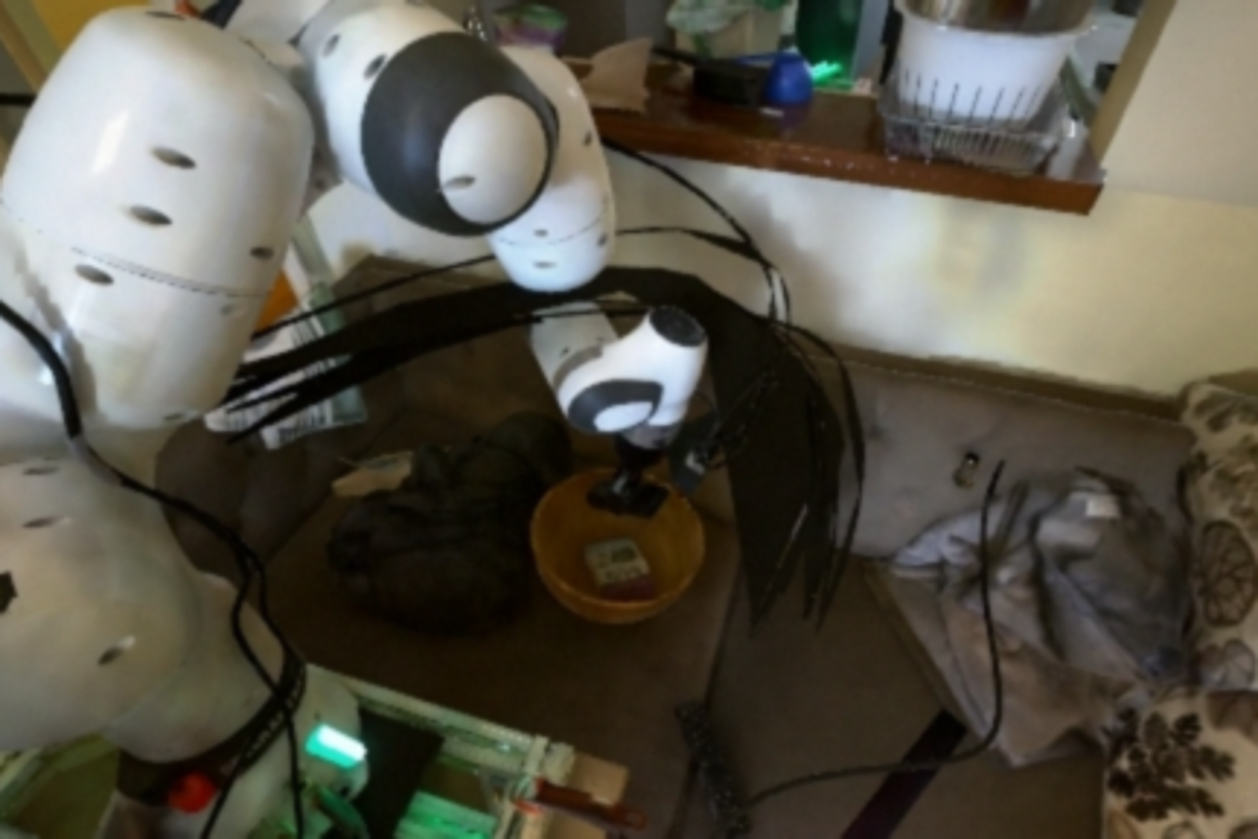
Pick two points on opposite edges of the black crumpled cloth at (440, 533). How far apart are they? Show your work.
True size: about 31.7 cm
Edge pixels: (409, 629), (472, 440)
Size in pixels = sqrt((472 - 409)^2 + (629 - 440)^2) = 199 px
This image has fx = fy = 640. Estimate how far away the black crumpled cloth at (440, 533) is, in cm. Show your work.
Distance = focal length * true size / size in pixels = 640 * 31.7 / 199 = 101.9 cm
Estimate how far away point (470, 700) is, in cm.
95.5
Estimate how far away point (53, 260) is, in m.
0.28
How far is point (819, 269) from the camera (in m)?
1.13
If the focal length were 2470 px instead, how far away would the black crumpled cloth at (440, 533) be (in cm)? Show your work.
Distance = focal length * true size / size in pixels = 2470 * 31.7 / 199 = 393.5 cm
